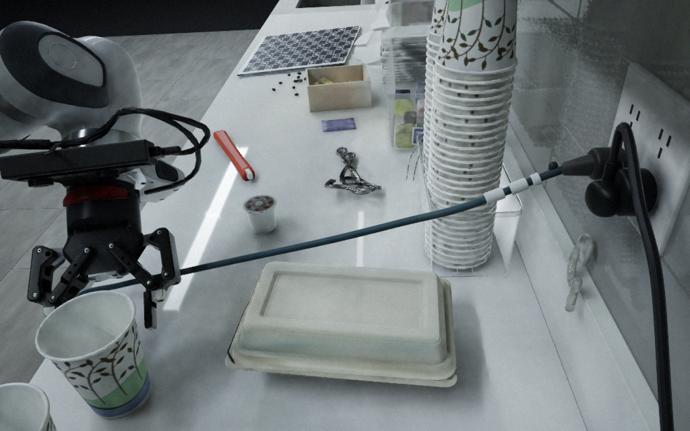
Q: How long is it, the coffee pod located at [265, 219] (millimetres)?
A: About 61 mm
Q: How long is it, the beige food container located at [298, 298] (millimetres)?
A: About 222 mm
Q: How long is it, the patterned paper cup located at [83, 353] (millimetres)?
A: About 131 mm
Q: How far from the camera would you say the paper cup located at [469, 46] is (millimetres)?
A: About 524 mm
Q: Does a 24 mm opening suffice to grasp the coffee pod located at [265, 219] across its width?
A: No
Q: Can you see whether the patterned paper cup located at [83, 353] or the coffee pod located at [265, 219] is farther from the camera?
A: The coffee pod
Q: What distance separates the dark cable located at [546, 175] from the camera (millimetres)?
A: About 457 mm
